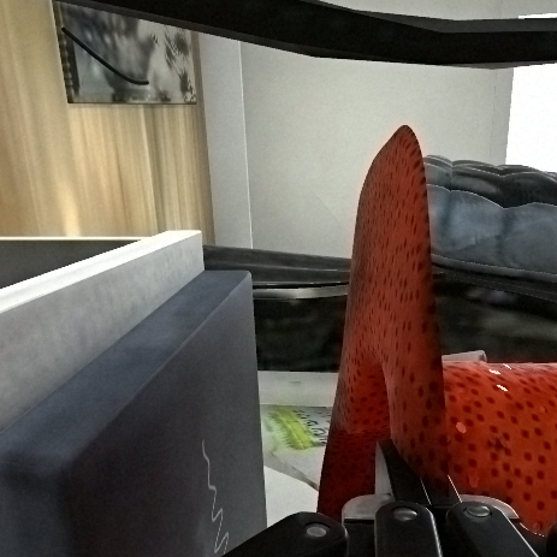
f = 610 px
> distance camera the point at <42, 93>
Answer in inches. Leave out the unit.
51.1
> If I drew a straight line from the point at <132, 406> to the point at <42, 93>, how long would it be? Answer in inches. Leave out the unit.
47.0
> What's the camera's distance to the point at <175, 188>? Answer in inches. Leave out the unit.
77.0
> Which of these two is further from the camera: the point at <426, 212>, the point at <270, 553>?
point at <426, 212>
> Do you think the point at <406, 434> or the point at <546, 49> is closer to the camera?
point at <546, 49>
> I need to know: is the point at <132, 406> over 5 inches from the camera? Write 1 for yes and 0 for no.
1
